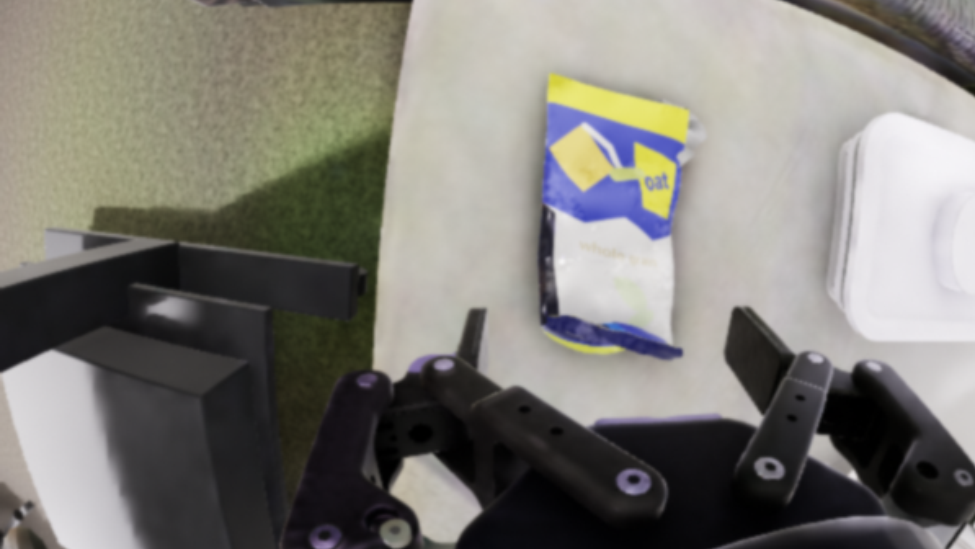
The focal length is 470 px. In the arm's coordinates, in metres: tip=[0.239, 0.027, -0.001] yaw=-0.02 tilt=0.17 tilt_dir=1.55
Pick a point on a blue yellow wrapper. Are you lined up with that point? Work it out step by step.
Blue yellow wrapper: at (596, 131)
Going straight down, the gripper lands at: (599, 302)
Error right in the image: about -0.001 m
Error up in the image: about 0.070 m
Image right, in the arm's axes = (cos(yaw), sin(yaw)) = (cos(-0.02), sin(-0.02)) = (1.000, -0.020)
Image up, in the arm's axes = (-sin(yaw), cos(yaw)) = (0.020, 1.000)
Move = error right * image right + error up * image up = -0.001 * (1.000, -0.020) + 0.070 * (0.020, 1.000) = (0.000, 0.070) m
Target = tip + move = (0.239, 0.027) + (0.000, 0.070) = (0.239, 0.097) m
Distance to move = sqrt(0.000^2 + 0.070^2) = 0.070 m
Lined up (within 0.02 m)? 0.070 >= 0.02, so no
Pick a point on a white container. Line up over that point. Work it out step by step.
White container: at (917, 211)
Going straight down, the gripper lands at: (599, 302)
Error right in the image: about 0.151 m
Error up in the image: about 0.048 m
Image right, in the arm's axes = (cos(yaw), sin(yaw)) = (cos(-0.02), sin(-0.02)) = (1.000, -0.020)
Image up, in the arm's axes = (-sin(yaw), cos(yaw)) = (0.020, 1.000)
Move = error right * image right + error up * image up = 0.151 * (1.000, -0.020) + 0.048 * (0.020, 1.000) = (0.152, 0.045) m
Target = tip + move = (0.239, 0.027) + (0.152, 0.045) = (0.391, 0.072) m
Distance to move = sqrt(0.152^2 + 0.045^2) = 0.159 m
Already lined up (within 0.02 m)? 0.159 >= 0.02, so no
